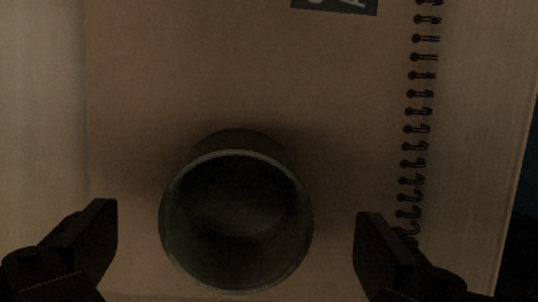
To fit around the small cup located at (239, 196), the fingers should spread 6 cm.
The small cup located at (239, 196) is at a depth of 18 cm.
